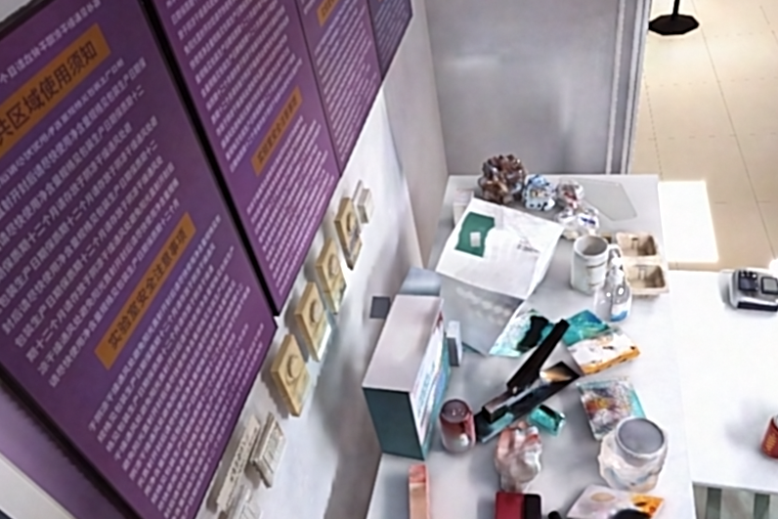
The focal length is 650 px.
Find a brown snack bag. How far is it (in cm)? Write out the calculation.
Position in the image: (504, 181)
Edges: (495, 203), (511, 154)
Size in the image = sqrt((511 - 495)**2 + (203 - 154)**2) = 52 px
True size ~ 14.3 cm
Distance = focal length * true size / size in the image = 650 * 14.3 / 52 = 178.8 cm
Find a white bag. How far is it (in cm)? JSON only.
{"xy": [493, 249], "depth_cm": 146.2}
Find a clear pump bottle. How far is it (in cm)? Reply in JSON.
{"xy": [610, 311], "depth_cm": 146.4}
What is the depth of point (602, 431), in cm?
127.0
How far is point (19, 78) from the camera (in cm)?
55.3
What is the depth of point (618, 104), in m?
2.520
